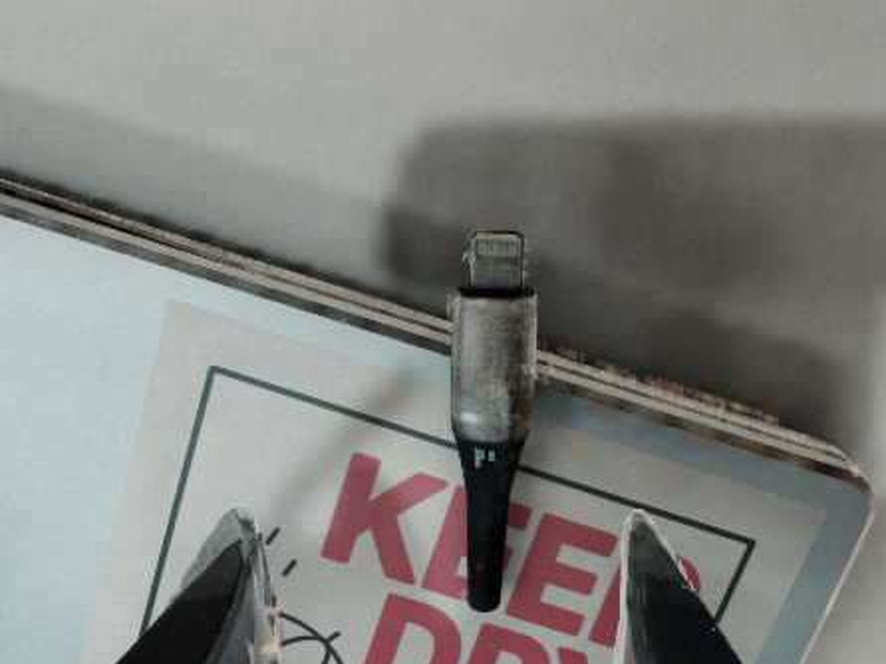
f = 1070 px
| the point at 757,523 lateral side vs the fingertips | Right. |
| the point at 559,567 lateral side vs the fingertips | Right. |
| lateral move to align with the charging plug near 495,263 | 5mm to the right. |
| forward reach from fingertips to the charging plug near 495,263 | 35mm. |
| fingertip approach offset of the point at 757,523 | 28mm. |
